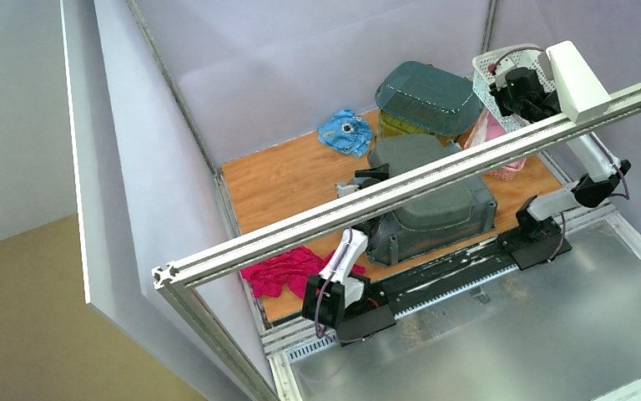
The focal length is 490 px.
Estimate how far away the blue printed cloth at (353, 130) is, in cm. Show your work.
True span ≈ 17.7 cm
Opposite edges: (331, 147), (366, 121)
Apparent span = √((366 − 331)² + (147 − 121)²) = 44 px
Distance = focal length × true span ÷ apparent span = 490 × 17.7 ÷ 44 = 197.1 cm
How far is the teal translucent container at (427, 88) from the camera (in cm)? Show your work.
True span ≈ 35.2 cm
Opposite edges: (383, 80), (478, 116)
Apparent span = √((478 − 383)² + (116 − 80)²) = 102 px
Distance = focal length × true span ÷ apparent span = 490 × 35.2 ÷ 102 = 169.1 cm
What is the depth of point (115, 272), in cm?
69.7
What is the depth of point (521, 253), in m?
1.565
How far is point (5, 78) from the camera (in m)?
1.427
